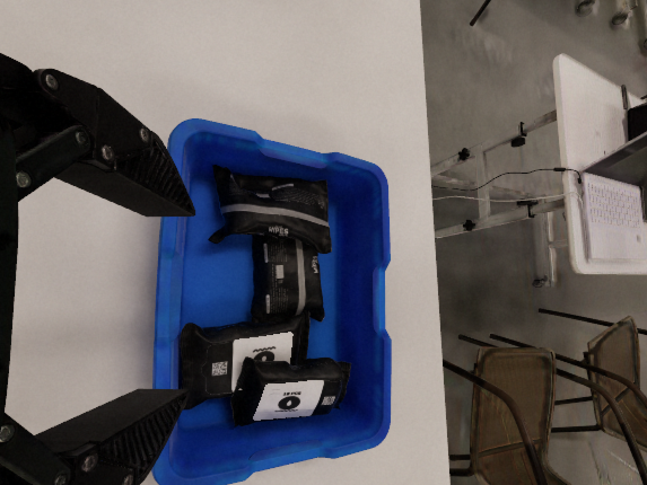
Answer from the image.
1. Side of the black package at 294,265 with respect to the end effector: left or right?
Right.
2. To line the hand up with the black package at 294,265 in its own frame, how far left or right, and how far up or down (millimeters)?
Right by 29 mm / up by 39 mm.
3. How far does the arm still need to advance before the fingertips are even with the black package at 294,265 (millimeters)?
~193 mm.
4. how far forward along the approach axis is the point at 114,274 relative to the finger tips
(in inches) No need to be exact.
~5 in.
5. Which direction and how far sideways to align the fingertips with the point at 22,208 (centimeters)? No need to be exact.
Left by 19 cm.
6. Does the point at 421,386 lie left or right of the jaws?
Right.
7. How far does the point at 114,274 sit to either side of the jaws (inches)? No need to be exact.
Left by 5 in.
